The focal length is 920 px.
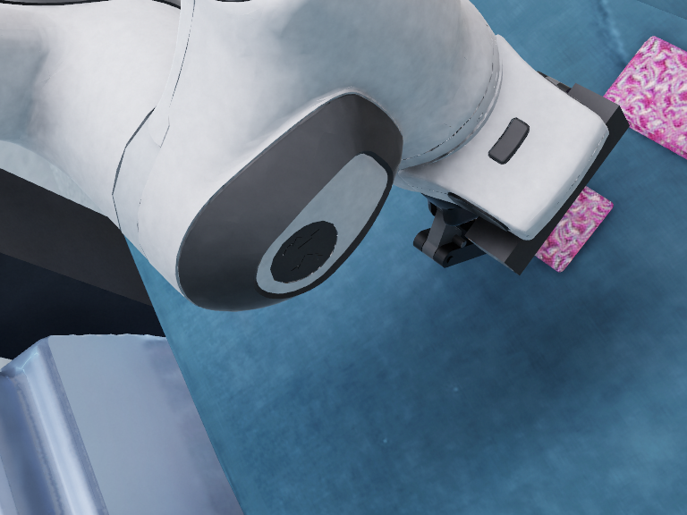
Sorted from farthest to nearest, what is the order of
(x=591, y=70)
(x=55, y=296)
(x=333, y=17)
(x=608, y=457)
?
1. (x=55, y=296)
2. (x=591, y=70)
3. (x=608, y=457)
4. (x=333, y=17)

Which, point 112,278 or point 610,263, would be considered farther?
point 112,278

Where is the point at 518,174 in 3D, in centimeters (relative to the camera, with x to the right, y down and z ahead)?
(7.8, -3.7, 41.4)

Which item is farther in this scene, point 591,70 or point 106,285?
point 106,285

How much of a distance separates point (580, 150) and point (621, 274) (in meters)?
0.199

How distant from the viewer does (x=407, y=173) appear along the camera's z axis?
430 millimetres

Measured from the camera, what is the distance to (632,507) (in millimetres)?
547

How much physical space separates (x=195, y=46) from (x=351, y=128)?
0.066m

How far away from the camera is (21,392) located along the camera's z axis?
0.854 meters

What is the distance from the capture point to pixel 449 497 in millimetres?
599

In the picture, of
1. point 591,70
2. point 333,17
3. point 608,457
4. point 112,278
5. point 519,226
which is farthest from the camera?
point 112,278

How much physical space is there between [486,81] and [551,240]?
0.744 feet

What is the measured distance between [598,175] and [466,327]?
0.133m

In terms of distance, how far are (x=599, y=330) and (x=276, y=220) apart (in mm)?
308

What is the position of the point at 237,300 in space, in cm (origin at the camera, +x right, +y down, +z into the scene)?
(-4.3, 1.8, 37.4)

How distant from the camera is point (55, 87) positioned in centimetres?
39.4

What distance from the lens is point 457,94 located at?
39.9cm

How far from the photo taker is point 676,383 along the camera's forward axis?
21.83 inches

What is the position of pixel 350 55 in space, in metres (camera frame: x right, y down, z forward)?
(0.002, -0.074, 0.339)

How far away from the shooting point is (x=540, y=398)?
0.589m

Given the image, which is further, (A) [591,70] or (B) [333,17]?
(A) [591,70]

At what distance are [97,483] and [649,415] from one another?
19.26 inches

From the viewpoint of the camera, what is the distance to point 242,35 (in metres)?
0.321
